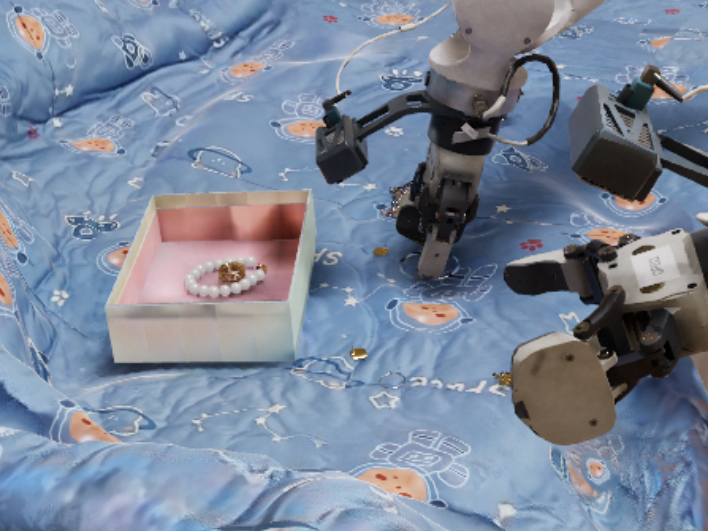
| Euclidean the surface at (x=260, y=205)–the open box at (x=206, y=221) | 55 millimeters |
| Euclidean the white pearl bracelet at (x=197, y=275)–the surface at (x=225, y=349) | 128 millimeters |
| Euclidean the surface at (x=648, y=271)–the surface at (x=461, y=73) | 382 millimeters |
| Euclidean the surface at (x=276, y=325)–the surface at (x=325, y=129) | 186 millimeters |
